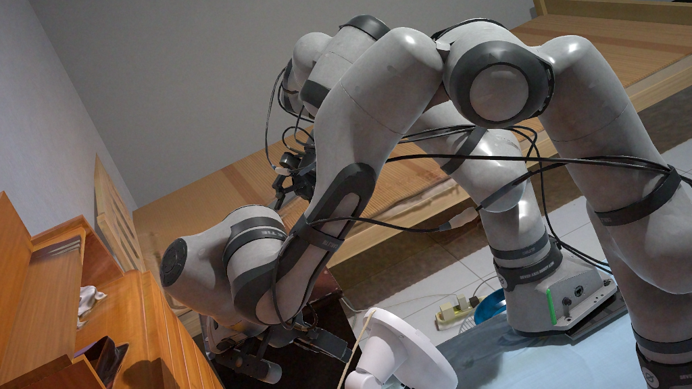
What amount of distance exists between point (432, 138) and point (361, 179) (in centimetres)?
43.3

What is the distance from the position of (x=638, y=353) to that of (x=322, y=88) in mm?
694

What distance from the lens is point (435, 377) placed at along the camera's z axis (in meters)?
1.429

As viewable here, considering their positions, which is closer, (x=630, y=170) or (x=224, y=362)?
(x=630, y=170)

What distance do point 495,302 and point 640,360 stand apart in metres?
1.098

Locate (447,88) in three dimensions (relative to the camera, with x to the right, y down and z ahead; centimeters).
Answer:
(12.5, -13.0, 98.0)

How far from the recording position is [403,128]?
3.294 ft

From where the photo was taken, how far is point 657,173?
100.4cm

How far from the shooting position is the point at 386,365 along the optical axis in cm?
139.9

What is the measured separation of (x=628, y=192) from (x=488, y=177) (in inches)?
14.75

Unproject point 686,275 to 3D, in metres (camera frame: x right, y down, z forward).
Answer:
(0.419, 0.100, 0.985)

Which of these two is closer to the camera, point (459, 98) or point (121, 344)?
point (459, 98)

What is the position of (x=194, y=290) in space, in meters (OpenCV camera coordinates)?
(-0.203, 0.128, 1.073)

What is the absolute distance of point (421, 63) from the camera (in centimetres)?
96.2

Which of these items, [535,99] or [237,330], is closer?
[535,99]

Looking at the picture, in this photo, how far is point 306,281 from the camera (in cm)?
102.3

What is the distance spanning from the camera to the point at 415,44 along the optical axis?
965 mm

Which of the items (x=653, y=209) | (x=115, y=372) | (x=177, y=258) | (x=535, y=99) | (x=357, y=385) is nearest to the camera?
(x=535, y=99)

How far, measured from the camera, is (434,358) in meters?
1.410

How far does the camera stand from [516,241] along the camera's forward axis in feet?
4.869

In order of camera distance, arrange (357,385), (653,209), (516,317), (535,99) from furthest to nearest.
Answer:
(516,317) > (357,385) > (653,209) > (535,99)

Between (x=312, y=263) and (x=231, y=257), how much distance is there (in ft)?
0.385

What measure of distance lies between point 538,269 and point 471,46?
67.6cm
